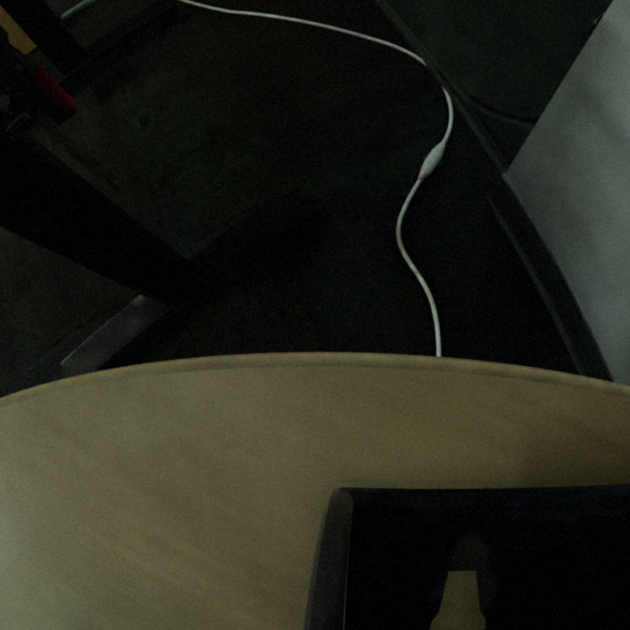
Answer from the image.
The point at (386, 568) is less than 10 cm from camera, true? yep
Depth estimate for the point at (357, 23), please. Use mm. 1005 mm
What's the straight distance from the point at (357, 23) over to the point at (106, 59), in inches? 28.1 in
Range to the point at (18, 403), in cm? 11.5 cm
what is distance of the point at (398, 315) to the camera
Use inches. 33.3 in
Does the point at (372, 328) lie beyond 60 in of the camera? nope
